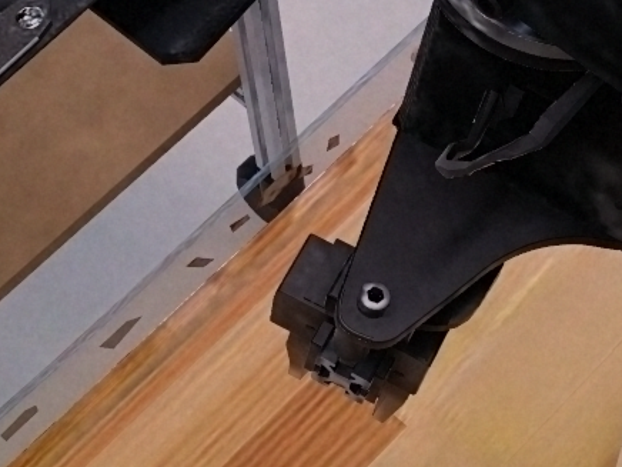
(1) The surface at (113,169): less than 250 centimetres from camera?
Solution: Yes
(2) Find the depth of the surface at (67,30). I need it in cm. No need to be exact. Just the number.
Solution: 105
(3) Is the surface at (471,306) further away from the camera than the surface at (270,89)?
Solution: No
